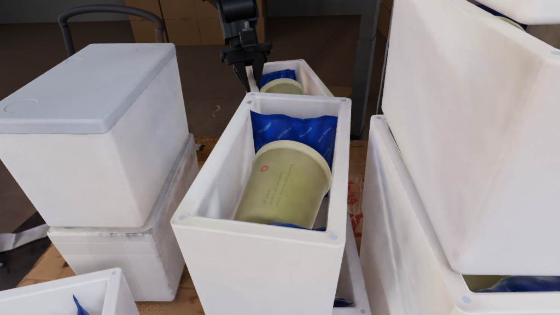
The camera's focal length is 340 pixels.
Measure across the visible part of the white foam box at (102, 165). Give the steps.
Physical size ≈ 26.3 cm
Endpoints: (29, 199), (188, 127)
Apparent size = √((188 - 29)² + (199 - 127)²) = 175 px
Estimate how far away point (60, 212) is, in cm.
44.6
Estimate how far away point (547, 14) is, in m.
0.178
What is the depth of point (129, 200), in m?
0.427
